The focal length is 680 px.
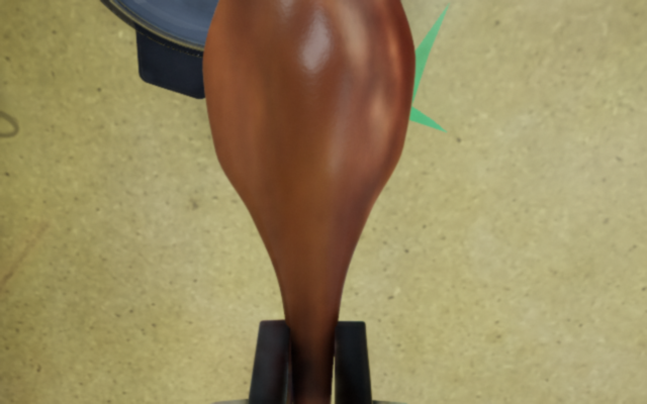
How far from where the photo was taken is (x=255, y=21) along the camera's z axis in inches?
4.97

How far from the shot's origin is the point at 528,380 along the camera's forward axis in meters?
0.37

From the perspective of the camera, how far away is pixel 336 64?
127 mm

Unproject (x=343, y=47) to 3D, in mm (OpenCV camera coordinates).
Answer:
(4, -29, 127)

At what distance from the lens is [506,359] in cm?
36.2

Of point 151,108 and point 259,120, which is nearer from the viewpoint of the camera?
point 259,120

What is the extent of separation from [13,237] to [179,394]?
119mm

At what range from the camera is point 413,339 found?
1.170 ft

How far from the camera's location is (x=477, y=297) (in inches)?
13.69

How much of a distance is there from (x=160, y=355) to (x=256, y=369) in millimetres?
238

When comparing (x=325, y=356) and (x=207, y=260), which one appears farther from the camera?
(x=207, y=260)

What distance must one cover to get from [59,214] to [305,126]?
23.4 centimetres

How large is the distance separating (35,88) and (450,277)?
21.6cm

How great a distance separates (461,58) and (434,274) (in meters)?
0.11

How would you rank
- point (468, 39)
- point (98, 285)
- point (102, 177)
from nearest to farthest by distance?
point (468, 39) < point (102, 177) < point (98, 285)

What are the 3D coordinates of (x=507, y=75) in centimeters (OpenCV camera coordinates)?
(8.3, -5.7, 30.7)

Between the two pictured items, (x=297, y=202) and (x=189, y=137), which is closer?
(x=297, y=202)

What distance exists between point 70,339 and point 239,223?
0.11 metres

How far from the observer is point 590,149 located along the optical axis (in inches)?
12.59

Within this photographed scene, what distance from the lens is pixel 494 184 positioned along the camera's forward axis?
1.068ft

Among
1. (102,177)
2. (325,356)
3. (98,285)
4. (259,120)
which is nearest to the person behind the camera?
(259,120)

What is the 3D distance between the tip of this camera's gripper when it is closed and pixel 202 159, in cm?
17.8

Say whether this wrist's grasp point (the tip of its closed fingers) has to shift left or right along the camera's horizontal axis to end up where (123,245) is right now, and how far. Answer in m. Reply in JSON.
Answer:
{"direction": "left", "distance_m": 0.096}

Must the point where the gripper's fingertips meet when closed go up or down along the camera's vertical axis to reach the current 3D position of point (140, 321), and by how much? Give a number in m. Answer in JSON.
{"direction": "down", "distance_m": 0.026}

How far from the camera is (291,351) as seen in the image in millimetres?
153

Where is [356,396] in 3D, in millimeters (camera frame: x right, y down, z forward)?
(6, 37, 128)

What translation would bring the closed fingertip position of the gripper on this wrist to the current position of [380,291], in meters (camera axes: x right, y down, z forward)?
(0.031, 0.010, 0.187)
